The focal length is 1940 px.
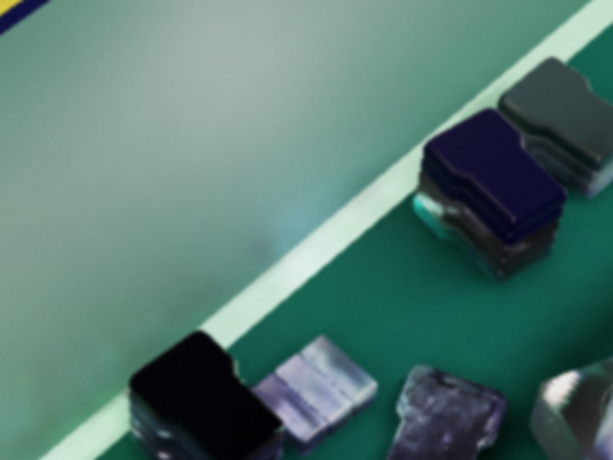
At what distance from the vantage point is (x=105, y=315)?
2111mm

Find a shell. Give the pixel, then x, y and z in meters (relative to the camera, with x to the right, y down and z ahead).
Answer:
[544, 92], at (0.270, -0.156, 2.247)

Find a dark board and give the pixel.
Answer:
[443,400]

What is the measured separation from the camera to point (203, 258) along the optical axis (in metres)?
2.165

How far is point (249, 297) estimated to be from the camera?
213.7cm

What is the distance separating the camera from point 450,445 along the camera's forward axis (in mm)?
2016

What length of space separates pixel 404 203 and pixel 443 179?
10.4 centimetres

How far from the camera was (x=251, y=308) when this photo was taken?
2.128 meters

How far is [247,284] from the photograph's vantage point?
2.147 meters

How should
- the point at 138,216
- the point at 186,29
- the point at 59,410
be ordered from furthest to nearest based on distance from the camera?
1. the point at 186,29
2. the point at 138,216
3. the point at 59,410

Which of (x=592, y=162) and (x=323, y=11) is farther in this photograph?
(x=323, y=11)

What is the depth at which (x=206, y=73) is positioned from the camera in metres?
2.328

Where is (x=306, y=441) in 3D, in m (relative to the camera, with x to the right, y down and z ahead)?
(0.000, 0.217, 1.991)

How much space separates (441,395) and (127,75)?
571 mm

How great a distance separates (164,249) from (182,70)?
10.46 inches

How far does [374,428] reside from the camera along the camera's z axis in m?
2.047

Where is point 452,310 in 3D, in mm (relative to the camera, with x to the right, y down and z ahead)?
(160, 89, 2144)

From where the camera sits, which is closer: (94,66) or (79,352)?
(79,352)

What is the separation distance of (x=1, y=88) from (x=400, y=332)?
1.866ft
